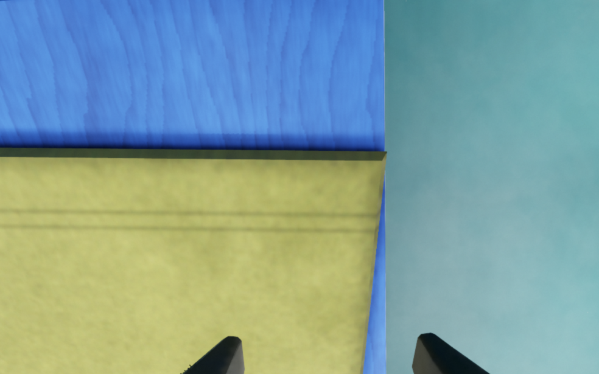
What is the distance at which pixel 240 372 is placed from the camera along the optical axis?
95 mm

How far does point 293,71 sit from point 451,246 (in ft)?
0.45

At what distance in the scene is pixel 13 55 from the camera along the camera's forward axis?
8.7cm

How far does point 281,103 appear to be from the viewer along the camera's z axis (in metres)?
0.09

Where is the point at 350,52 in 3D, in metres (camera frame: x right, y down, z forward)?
(0.010, -0.026, 0.085)

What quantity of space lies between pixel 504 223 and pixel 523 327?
0.07 metres

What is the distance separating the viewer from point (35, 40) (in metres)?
0.09

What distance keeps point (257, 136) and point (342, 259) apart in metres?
0.04

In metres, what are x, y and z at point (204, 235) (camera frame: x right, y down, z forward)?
(-0.022, 0.011, 0.102)

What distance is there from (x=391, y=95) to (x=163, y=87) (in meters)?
0.10

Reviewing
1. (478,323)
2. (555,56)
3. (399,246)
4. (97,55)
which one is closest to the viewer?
(97,55)

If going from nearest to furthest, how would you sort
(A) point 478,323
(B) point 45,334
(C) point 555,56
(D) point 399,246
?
(B) point 45,334, (C) point 555,56, (D) point 399,246, (A) point 478,323

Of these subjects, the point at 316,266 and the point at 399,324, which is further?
the point at 399,324

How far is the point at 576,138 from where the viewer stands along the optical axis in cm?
16.8

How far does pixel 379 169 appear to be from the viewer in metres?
0.09

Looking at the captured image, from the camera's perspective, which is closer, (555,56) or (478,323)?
(555,56)

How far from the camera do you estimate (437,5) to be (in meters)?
0.15

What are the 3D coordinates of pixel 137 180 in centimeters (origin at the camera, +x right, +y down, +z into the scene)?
(-3.5, -0.1, 9.5)

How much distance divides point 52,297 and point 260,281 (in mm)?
53

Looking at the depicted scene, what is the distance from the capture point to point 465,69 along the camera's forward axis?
0.16m

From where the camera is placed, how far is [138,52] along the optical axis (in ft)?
0.28

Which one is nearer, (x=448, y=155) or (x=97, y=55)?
(x=97, y=55)

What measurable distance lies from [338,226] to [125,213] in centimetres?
4.8
